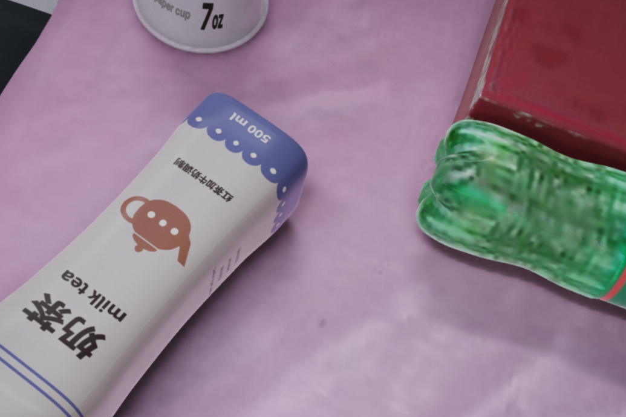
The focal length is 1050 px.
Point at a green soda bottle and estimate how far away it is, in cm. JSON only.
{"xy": [555, 194], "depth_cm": 47.9}
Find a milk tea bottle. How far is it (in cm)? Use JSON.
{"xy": [32, 351], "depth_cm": 41.2}
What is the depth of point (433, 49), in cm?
58.6
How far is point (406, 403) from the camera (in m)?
0.488
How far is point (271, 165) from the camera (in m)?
0.466
